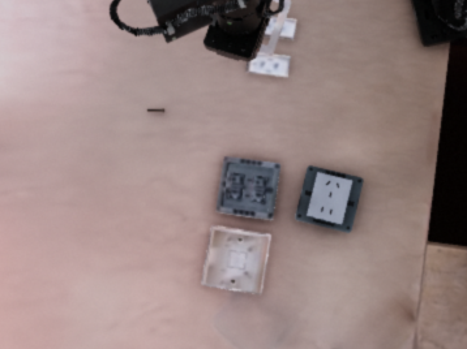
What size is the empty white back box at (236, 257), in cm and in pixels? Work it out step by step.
Physical span ~ 8.9 cm
Edge pixels: (231, 290), (241, 229)
Span in pixels = sqrt((241 - 231)**2 + (290 - 229)**2) = 62 px
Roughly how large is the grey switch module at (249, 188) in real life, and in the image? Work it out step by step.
Physical span ~ 8.3 cm
Edge pixels: (219, 184), (276, 192)
Span in pixels = sqrt((276 - 219)**2 + (192 - 184)**2) = 58 px
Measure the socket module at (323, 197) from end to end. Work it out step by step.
Physical span ~ 8.1 cm
Edge pixels: (301, 192), (357, 206)
Span in pixels = sqrt((357 - 301)**2 + (206 - 192)**2) = 58 px
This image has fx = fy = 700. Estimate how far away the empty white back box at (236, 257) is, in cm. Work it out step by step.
Depth = focal length * physical span / span in pixels = 700 * 8.9 / 62 = 100.5 cm
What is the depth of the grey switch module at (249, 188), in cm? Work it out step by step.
Depth = focal length * physical span / span in pixels = 700 * 8.3 / 58 = 100.2 cm
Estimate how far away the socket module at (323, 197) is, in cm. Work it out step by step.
Depth = focal length * physical span / span in pixels = 700 * 8.1 / 58 = 97.8 cm
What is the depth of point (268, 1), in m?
0.89
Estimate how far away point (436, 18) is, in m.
1.03
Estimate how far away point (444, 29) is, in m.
1.02
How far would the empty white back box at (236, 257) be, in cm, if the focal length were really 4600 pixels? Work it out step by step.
Depth = focal length * physical span / span in pixels = 4600 * 8.9 / 62 = 660.3 cm
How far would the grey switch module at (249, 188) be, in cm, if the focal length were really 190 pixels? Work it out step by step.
Depth = focal length * physical span / span in pixels = 190 * 8.3 / 58 = 27.2 cm
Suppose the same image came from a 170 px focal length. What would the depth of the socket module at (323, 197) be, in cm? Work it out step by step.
Depth = focal length * physical span / span in pixels = 170 * 8.1 / 58 = 23.7 cm
